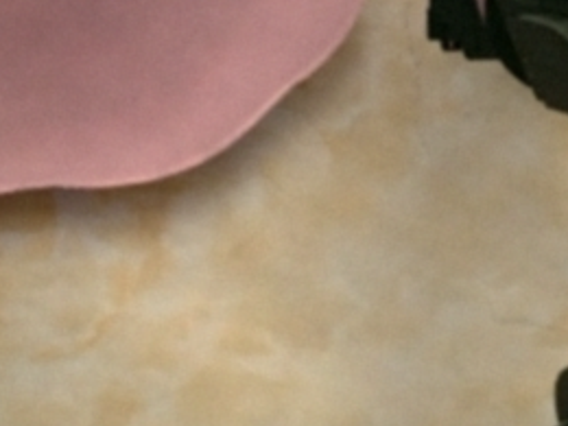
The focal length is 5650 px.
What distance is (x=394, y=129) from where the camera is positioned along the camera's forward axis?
207.9 cm

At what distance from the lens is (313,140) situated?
6.806 feet

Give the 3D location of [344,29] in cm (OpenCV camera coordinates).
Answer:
(2.2, -6.7, 207.3)

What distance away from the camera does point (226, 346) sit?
6.607ft

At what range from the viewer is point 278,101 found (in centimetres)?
208.5

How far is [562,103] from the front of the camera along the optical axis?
1730 mm

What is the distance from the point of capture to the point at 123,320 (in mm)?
2019

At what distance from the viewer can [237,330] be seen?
2.018m

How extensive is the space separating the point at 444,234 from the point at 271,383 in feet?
0.306

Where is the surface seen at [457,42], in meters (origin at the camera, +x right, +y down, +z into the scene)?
(0.058, -0.057, 1.903)

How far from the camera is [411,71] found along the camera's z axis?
209.7cm

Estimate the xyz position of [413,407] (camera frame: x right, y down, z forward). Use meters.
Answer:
(0.046, 0.069, 2.001)

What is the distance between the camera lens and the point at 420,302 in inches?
79.92
